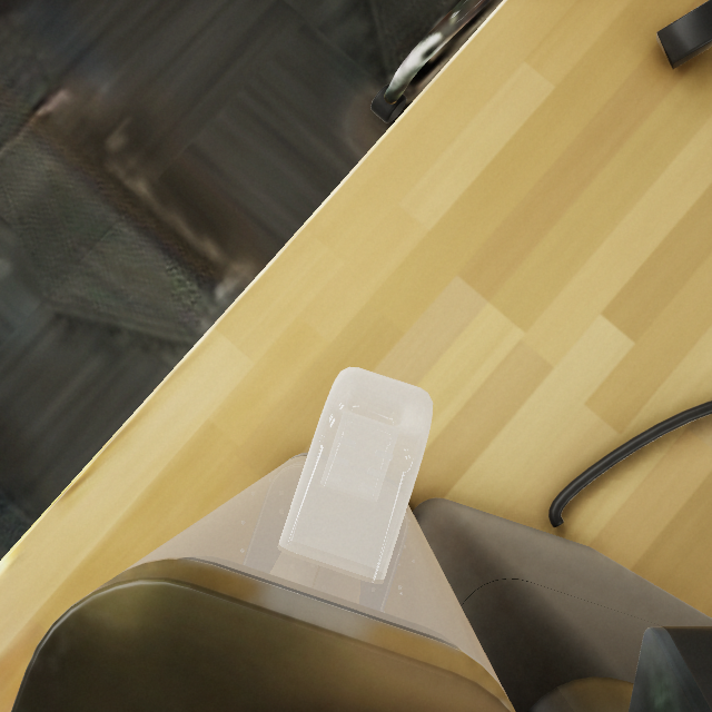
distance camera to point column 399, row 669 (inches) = 4
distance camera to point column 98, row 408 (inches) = 45
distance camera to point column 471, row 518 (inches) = 13
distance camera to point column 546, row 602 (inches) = 7
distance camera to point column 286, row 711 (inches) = 4
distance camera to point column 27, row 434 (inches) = 45
